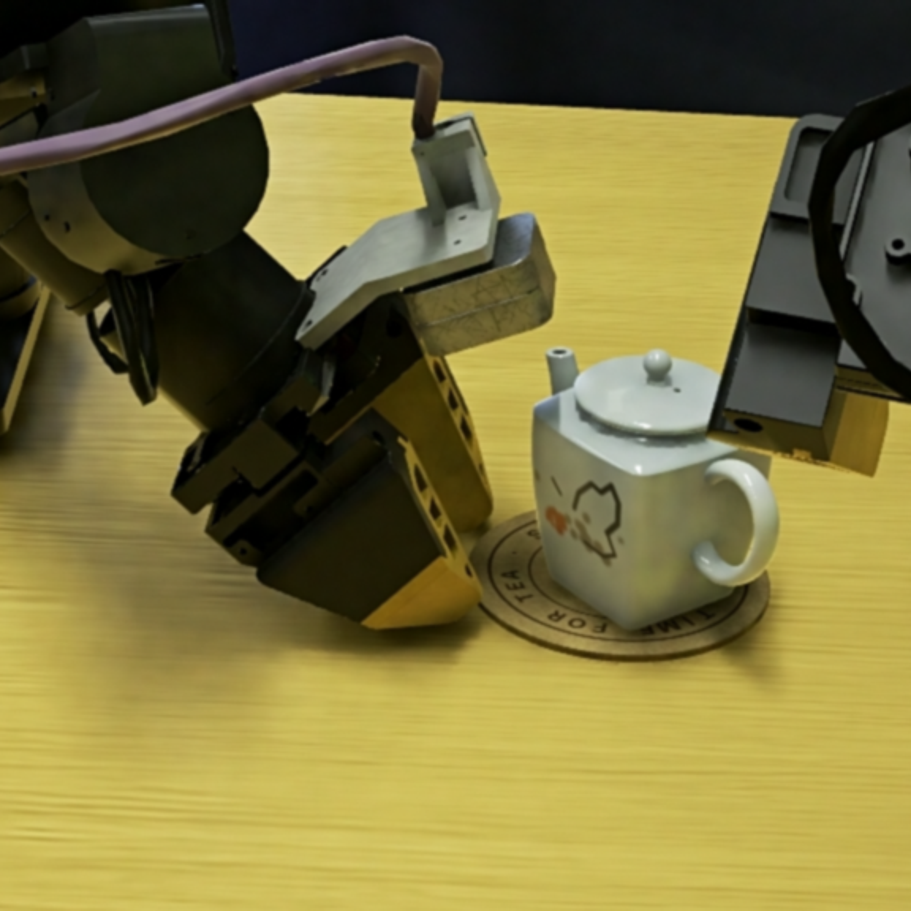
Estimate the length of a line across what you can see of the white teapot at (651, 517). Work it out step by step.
Actual size: about 8.5 cm
Edges: (531, 454), (759, 574)
Apparent size = sqrt((759 - 531)^2 + (574 - 454)^2) = 258 px
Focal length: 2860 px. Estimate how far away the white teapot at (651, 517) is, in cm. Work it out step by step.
Distance from the camera = focal length * actual size / apparent size = 2860 * 8.5 / 258 = 94.2 cm
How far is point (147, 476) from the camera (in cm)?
100.5
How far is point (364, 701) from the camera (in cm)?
88.1
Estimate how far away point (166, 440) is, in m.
1.03
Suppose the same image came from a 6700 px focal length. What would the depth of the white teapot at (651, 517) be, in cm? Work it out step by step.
Distance from the camera = focal length * actual size / apparent size = 6700 * 8.5 / 258 = 220.7 cm
